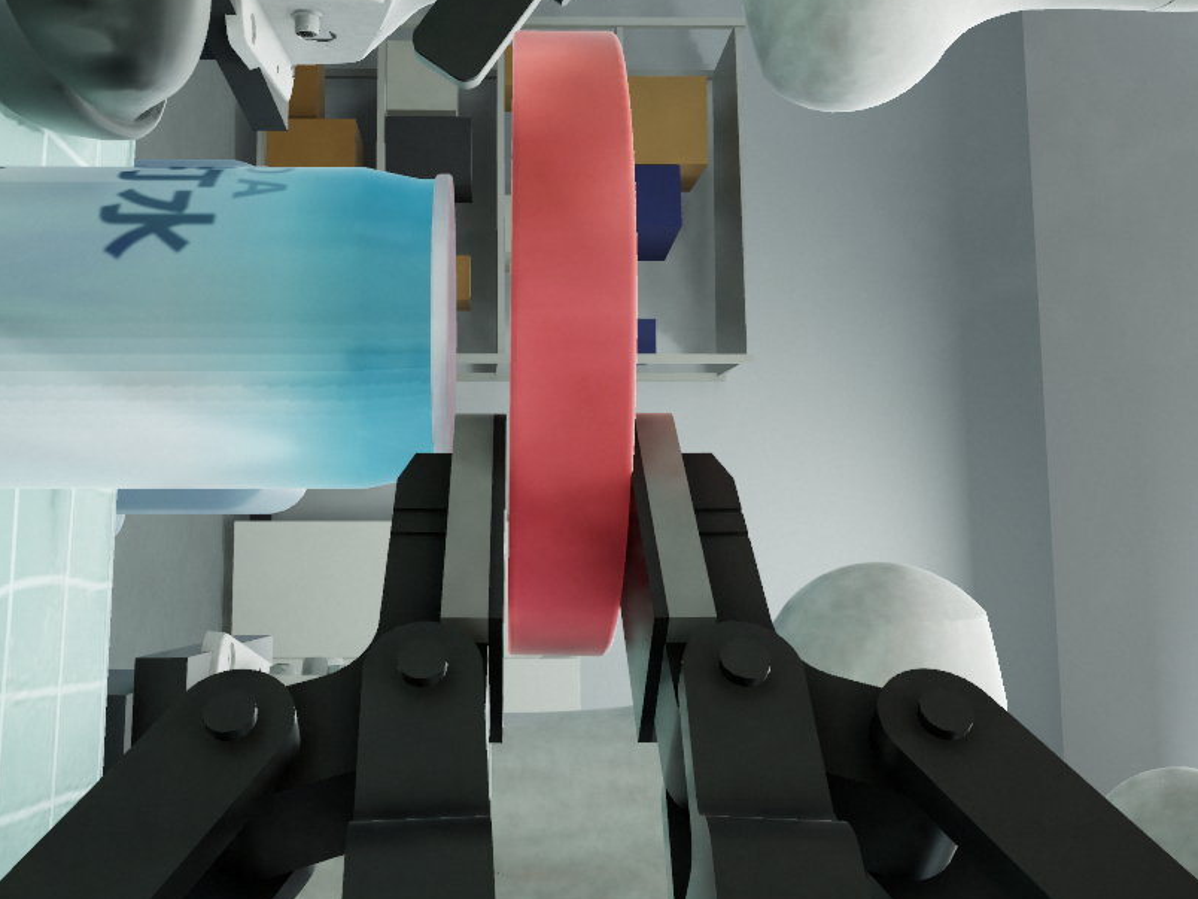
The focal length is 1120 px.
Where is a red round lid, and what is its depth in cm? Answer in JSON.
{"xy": [574, 216], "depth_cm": 13.4}
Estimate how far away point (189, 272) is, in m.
0.157
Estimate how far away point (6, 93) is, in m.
0.337
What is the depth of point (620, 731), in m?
0.525
